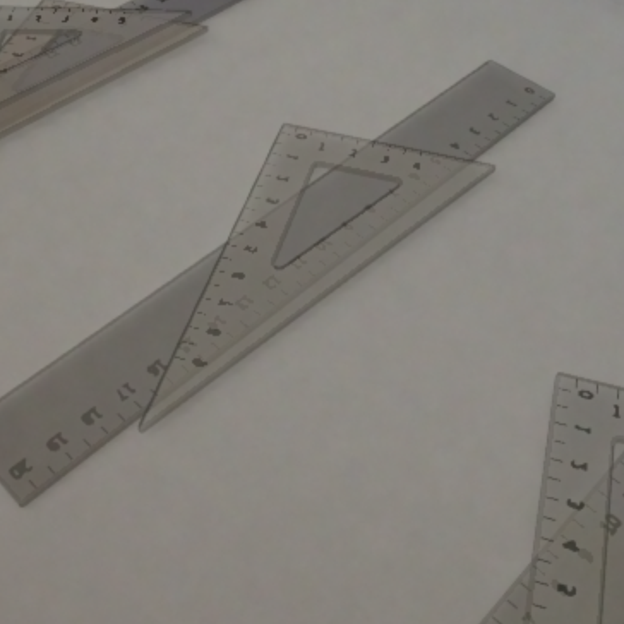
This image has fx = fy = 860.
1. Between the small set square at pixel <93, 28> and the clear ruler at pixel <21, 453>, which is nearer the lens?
That's the clear ruler.
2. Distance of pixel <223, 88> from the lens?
About 28.8cm.
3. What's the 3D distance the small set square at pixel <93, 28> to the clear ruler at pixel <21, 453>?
Straight line: 16.6cm.
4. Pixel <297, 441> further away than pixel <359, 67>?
no
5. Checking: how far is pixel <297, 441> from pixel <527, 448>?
My estimate is 5.5cm.
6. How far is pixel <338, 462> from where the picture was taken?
It's about 20.2cm away.
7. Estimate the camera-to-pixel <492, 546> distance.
19.0cm or so.
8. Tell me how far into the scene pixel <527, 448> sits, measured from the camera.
I'd estimate 20.5cm.
